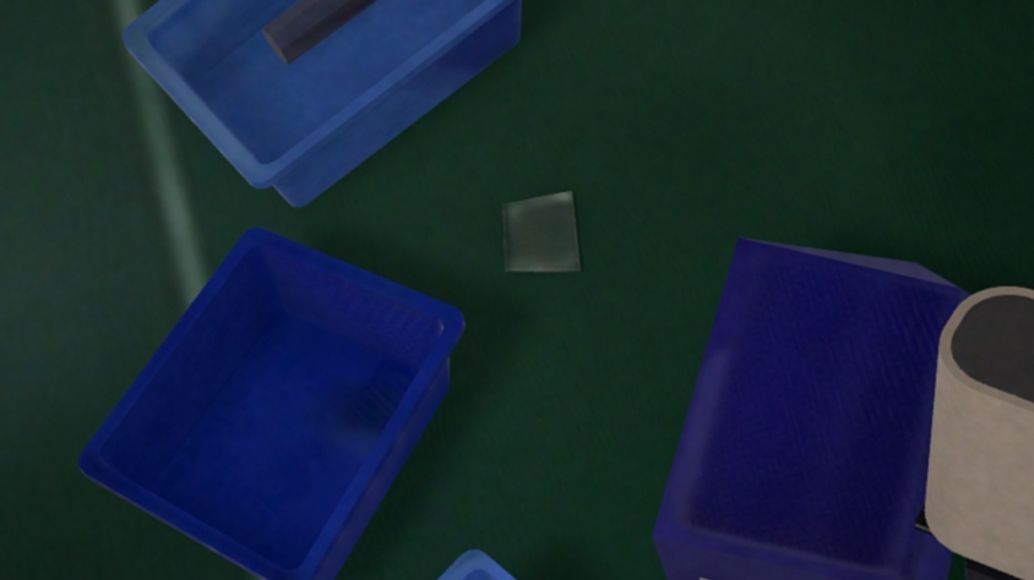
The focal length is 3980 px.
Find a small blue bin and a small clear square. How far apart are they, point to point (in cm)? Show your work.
Small blue bin: pixel (219, 455), depth ≈ 150.4 cm
Small clear square: pixel (553, 231), depth ≈ 152.3 cm
Offset across the image ≈ 15.2 cm
Depth offset = 152.3 − 150.4 = 1.9 cm
Straight-line distance = √(offset across the image² + depth offset²) = √(15.2² + 1.9²) = 15.3 cm
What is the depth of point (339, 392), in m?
1.508
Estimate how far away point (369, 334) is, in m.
1.504
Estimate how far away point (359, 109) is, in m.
1.501
